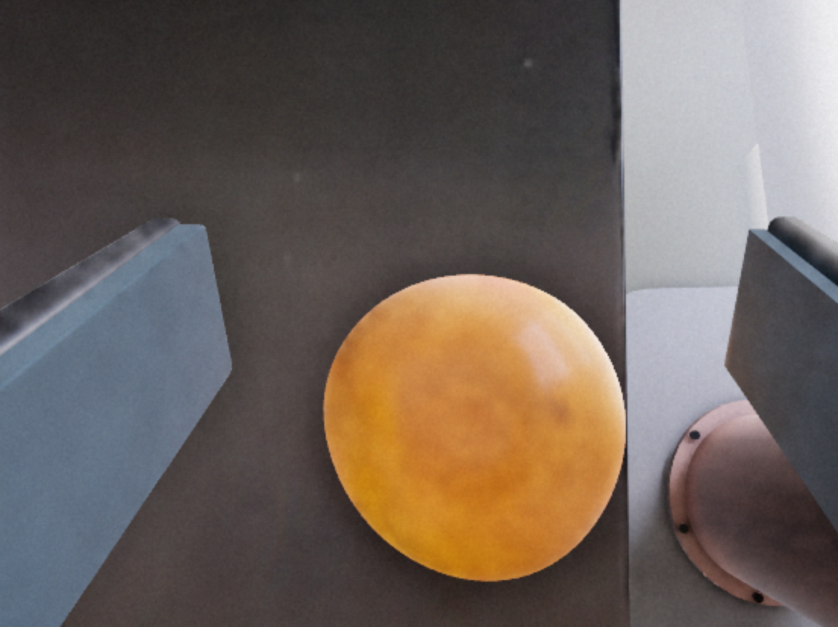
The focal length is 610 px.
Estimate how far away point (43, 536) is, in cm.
4.7
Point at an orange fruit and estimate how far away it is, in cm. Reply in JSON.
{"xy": [488, 491], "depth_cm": 7.5}
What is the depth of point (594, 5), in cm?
13.3
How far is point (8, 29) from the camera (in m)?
0.130
